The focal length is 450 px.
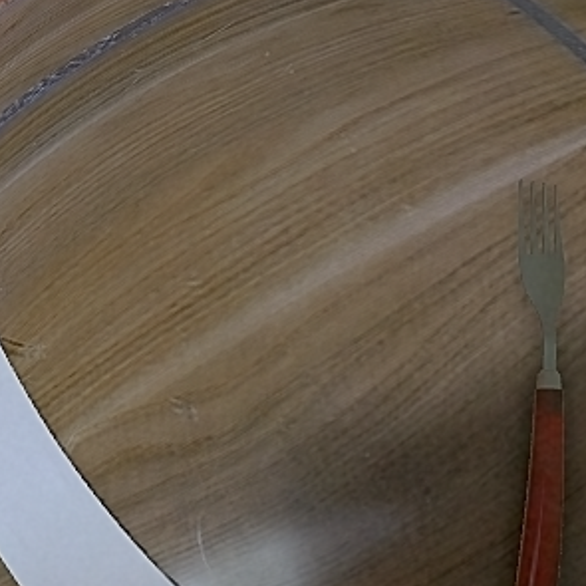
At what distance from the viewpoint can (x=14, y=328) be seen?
0.217 metres

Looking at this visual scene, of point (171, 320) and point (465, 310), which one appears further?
point (171, 320)

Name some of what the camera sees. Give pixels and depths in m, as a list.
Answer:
- fork [547,535]: 0.126 m

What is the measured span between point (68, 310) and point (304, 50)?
19.6 cm

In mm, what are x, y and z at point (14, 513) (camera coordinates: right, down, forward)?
(-149, 106, 181)

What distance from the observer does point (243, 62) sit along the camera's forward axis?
249mm

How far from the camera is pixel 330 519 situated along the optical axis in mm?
156

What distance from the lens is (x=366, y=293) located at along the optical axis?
0.184 metres

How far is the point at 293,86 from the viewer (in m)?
0.234

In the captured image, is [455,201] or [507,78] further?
[507,78]

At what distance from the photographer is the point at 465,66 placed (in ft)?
0.721

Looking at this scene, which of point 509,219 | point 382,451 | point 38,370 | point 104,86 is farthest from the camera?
point 104,86

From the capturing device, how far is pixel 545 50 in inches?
8.55

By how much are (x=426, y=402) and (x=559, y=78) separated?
20.4 cm

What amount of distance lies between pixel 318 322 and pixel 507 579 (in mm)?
131

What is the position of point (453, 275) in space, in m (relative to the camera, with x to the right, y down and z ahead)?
(0.067, -0.008, 0.179)

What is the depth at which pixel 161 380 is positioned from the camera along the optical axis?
189 mm

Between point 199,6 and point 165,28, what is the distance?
0.030 m
